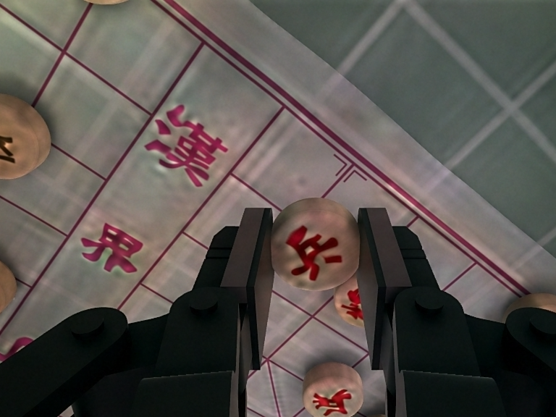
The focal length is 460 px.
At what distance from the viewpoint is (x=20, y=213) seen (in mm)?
168

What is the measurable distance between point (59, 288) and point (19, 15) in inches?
3.82

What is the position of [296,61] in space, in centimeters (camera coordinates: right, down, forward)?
(0.6, -4.4, 13.8)

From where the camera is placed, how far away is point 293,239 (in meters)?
0.12

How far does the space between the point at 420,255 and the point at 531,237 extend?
8.1 cm

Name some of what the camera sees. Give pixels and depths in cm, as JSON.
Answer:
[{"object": "xiangqi soldier", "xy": [307, 262], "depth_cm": 12.1}]

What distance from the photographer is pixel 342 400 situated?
18.5 centimetres

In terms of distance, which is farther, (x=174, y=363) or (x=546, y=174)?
(x=546, y=174)

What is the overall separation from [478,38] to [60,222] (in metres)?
0.15

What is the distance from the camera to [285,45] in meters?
0.14

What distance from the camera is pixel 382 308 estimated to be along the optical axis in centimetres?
9.0

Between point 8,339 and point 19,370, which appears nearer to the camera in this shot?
point 19,370

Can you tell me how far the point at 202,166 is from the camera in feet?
0.51

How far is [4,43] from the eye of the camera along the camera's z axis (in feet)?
0.47

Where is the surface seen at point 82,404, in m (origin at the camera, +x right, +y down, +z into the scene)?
(-0.032, 0.032, 0.079)

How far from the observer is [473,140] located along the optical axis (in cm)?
14.5

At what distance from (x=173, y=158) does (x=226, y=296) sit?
81mm

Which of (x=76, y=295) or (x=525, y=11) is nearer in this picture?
(x=525, y=11)
